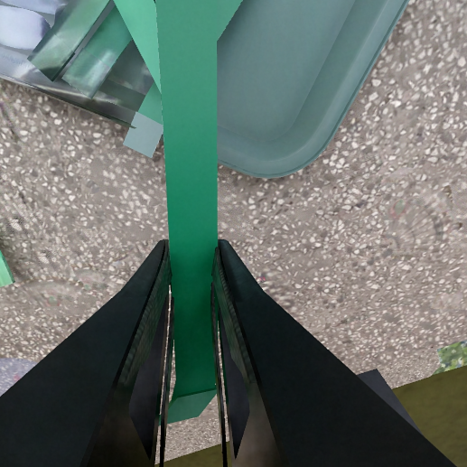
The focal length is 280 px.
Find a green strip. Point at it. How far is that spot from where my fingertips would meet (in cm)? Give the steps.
Where the fingertips would meet: at (191, 255), depth ≈ 10.2 cm
Green strip: at (188, 200), depth ≈ 8.7 cm
Forward = object depth − fingertip depth = 8.7 − 10.2 = -1.5 cm
Right of the fingertips ≈ -0.1 cm
Down from the fingertips ≈ -1.9 cm
Straight-line distance = √(forward² + right² + down²) = √((-1.5)² + (-0.1)² + (-1.9)²) = 2.4 cm
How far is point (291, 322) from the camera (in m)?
0.056
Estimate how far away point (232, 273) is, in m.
0.076
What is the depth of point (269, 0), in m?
0.143
